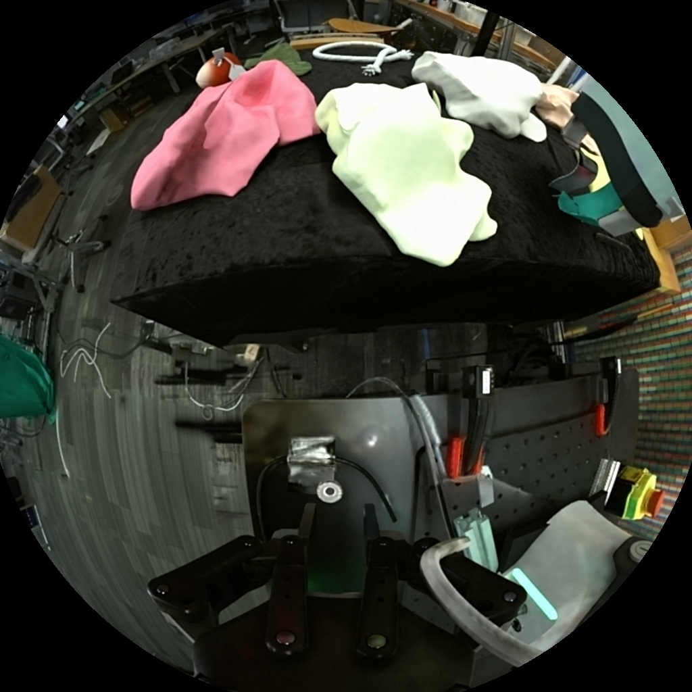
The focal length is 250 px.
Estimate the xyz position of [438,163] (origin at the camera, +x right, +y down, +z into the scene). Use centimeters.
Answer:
(6.9, -13.5, 14.3)

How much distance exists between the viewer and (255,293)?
23.1 centimetres

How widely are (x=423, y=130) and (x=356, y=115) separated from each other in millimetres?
59

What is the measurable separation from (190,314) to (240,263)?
0.13 m

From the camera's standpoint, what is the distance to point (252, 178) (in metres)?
0.19

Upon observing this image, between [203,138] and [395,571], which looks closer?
[395,571]

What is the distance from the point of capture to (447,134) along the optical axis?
0.16 m

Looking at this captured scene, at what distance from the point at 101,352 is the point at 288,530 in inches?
66.95

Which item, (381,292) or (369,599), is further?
(381,292)

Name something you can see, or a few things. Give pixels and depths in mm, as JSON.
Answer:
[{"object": "white towel", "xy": [472, 104], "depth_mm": 190}]

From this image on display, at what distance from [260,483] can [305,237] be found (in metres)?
0.21

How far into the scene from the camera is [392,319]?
39.0cm

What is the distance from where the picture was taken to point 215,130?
0.16 meters

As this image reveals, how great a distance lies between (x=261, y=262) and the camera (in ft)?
0.59

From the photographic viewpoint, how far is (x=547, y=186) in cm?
20.6

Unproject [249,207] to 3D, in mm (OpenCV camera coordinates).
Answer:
(-85, -123, 189)

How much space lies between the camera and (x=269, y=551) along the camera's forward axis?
84 mm

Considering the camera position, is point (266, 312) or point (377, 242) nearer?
point (377, 242)
